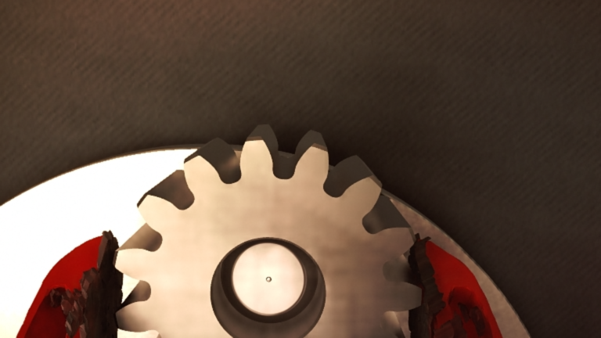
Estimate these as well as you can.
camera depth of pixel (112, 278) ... 3.9 in
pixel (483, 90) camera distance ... 5.0 in
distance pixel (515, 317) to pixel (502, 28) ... 2.1 in
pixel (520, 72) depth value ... 5.0 in
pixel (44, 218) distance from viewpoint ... 4.8 in
